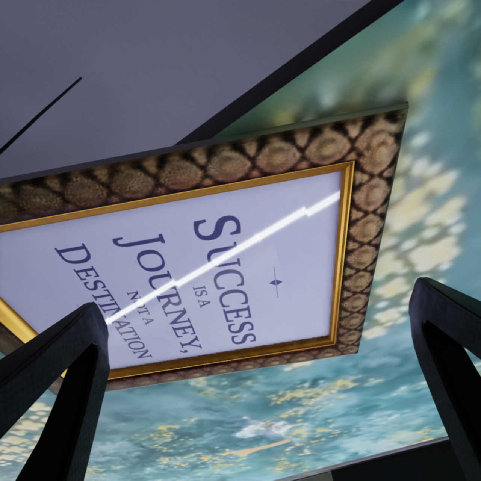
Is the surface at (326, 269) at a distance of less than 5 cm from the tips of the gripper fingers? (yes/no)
no
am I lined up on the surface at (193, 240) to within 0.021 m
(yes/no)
no
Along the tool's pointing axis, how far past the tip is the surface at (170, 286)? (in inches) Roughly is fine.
roughly 3 in
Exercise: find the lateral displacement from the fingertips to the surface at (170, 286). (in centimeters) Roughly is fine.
left by 4 cm
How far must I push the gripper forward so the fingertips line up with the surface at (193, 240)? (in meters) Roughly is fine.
roughly 0.07 m
